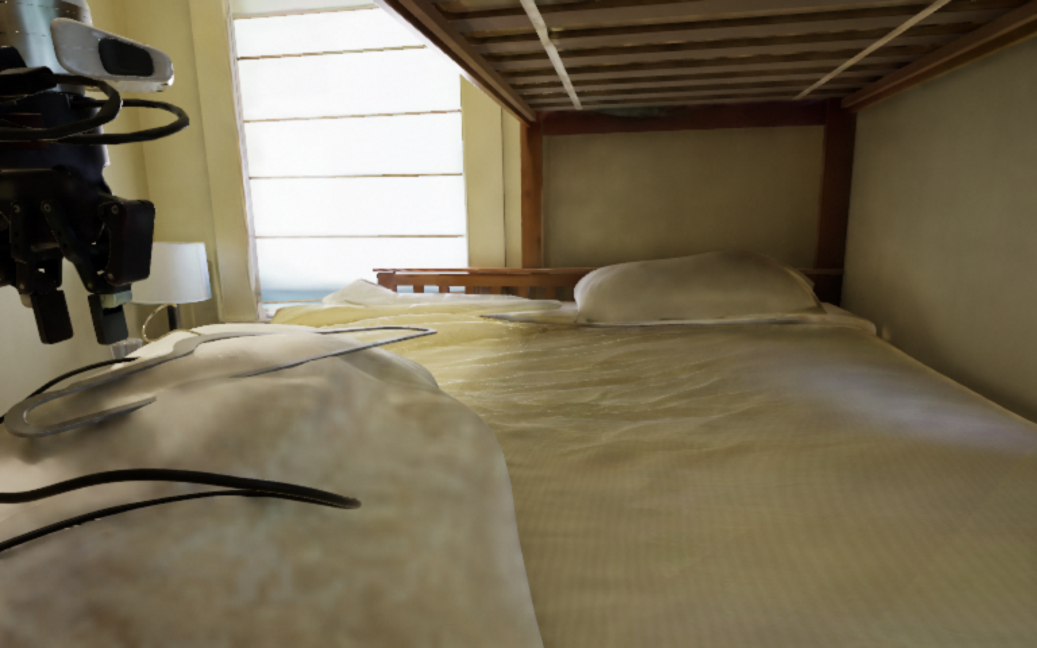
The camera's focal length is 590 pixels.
The grey clothes hanger at (18,420) appears at a camera distance of thirty-six centimetres.
The camera sees the bunk bed at (800,87) at a depth of one hundred sixty-two centimetres.
The true length of the white pillow at (637,301), not its pixel size, is sixty-seven centimetres.
Of the white pillow at (637,301) and the black cable at (173,475), the lower depth value goes to the black cable.
